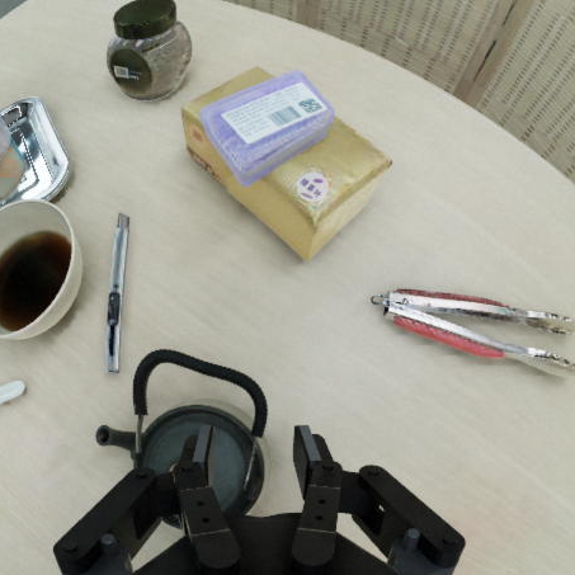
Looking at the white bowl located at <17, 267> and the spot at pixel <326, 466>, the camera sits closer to the spot at pixel <326, 466>.
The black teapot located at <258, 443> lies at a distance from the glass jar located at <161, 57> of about 36.8 centimeters.
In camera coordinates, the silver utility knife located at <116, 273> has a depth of 30.6 centimeters.
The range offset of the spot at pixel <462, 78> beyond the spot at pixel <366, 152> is 54.3 centimeters.
